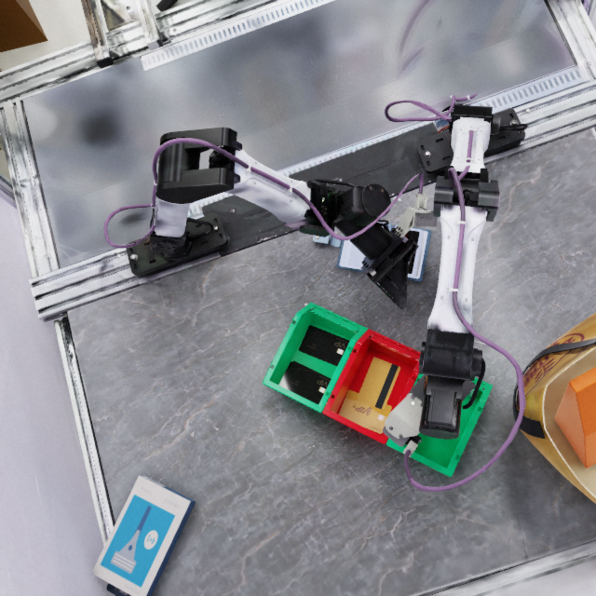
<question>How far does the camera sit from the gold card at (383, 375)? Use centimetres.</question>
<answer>139 centimeters</answer>
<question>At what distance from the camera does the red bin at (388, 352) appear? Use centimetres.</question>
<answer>139 centimeters</answer>
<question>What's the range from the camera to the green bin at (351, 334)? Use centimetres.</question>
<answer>141 centimeters</answer>
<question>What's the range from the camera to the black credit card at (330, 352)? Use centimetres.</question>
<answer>142 centimeters</answer>
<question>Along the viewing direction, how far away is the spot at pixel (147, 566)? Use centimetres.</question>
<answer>134 centimeters</answer>
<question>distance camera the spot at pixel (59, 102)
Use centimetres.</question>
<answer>166 centimeters</answer>
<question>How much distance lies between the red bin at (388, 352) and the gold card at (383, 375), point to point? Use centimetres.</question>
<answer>4 centimeters</answer>
